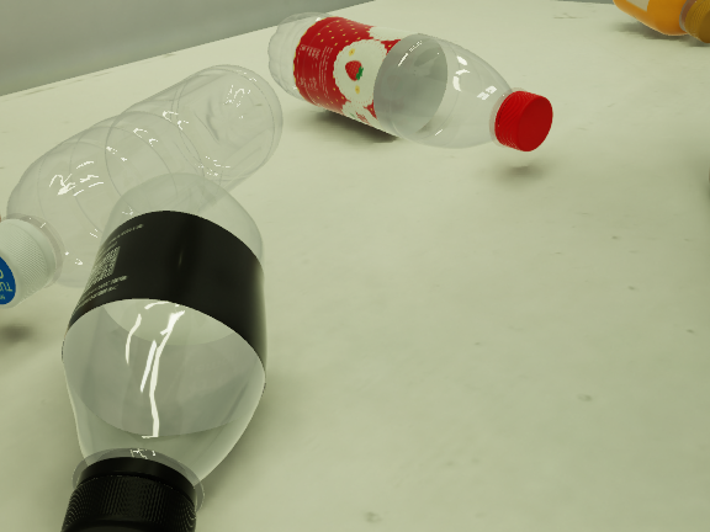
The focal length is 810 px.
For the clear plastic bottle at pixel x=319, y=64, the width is 6.2 cm.
